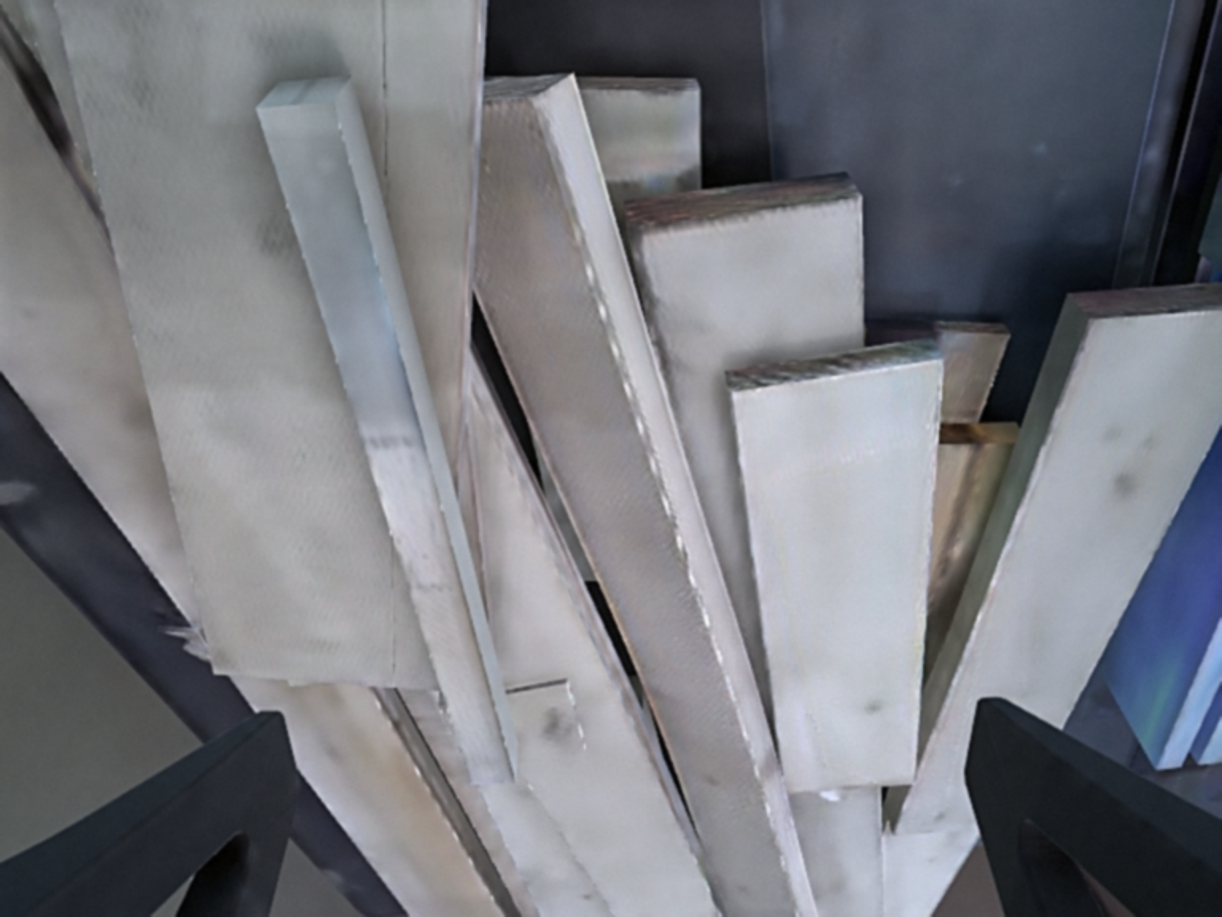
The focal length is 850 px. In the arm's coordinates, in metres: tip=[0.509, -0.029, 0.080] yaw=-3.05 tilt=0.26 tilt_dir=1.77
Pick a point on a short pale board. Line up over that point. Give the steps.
Short pale board: pixel (875, 414)
Spot straight below the gripper: (602, 241)
Gap right in the image ≈ 0.080 m
Gap up in the image ≈ -0.058 m
Image right, in the arm's axes = (cos(yaw), sin(yaw)) = (cos(-3.05), sin(-3.05)) = (-0.996, -0.091)
Image up, in the arm's axes = (-sin(yaw), cos(yaw)) = (0.091, -0.996)
Move = gap right × image right + gap up × image up = 0.080 × (-0.996, -0.091) + (-0.058) × (0.091, -0.996) = (-0.085, 0.050) m
Goal = tip + move = (0.509, -0.029) + (-0.085, 0.050) = (0.424, 0.021) m
Distance to move = √((-0.085)² + 0.050²) = 0.099 m
Already lined up (within 0.02 m)? 0.099 ≥ 0.02, so no
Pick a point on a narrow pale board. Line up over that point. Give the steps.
Narrow pale board: pixel (624, 487)
Spot straight below the gripper: (602, 241)
Gap right in the image ≈ 0.003 m
Gap up in the image ≈ -0.088 m
Image right, in the arm's axes = (cos(yaw), sin(yaw)) = (cos(-3.05), sin(-3.05)) = (-0.996, -0.091)
Image up, in the arm's axes = (-sin(yaw), cos(yaw)) = (0.091, -0.996)
Move = gap right × image right + gap up × image up = 0.003 × (-0.996, -0.091) + (-0.088) × (0.091, -0.996) = (-0.011, 0.087) m
Goal = tip + move = (0.509, -0.029) + (-0.011, 0.087) = (0.498, 0.058) m
Distance to move = √((-0.011)² + 0.087²) = 0.088 m
Already lined up (within 0.02 m)? 0.088 ≥ 0.02, so no
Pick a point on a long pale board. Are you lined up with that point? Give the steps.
Long pale board: pixel (622, 854)
Spot straight below the gripper: (602, 241)
Gap right in the image ≈ -0.005 m, after correcting for the viewing angle (in raw pixels, the point is right of the landing spot)
Gap up in the image ≈ -0.351 m
Image right, in the arm's axes = (cos(yaw), sin(yaw)) = (cos(-3.05), sin(-3.05)) = (-0.996, -0.091)
Image up, in the arm's axes = (-sin(yaw), cos(yaw)) = (0.091, -0.996)
Move = gap right × image right + gap up × image up = -0.005 × (-0.996, -0.091) + (-0.351) × (0.091, -0.996) = (-0.027, 0.350) m
Goal = tip + move = (0.509, -0.029) + (-0.027, 0.350) = (0.482, 0.321) m
Distance to move = √((-0.027)² + 0.350²) = 0.351 m
Lined up (within 0.02 m)? 0.351 ≥ 0.02, so no
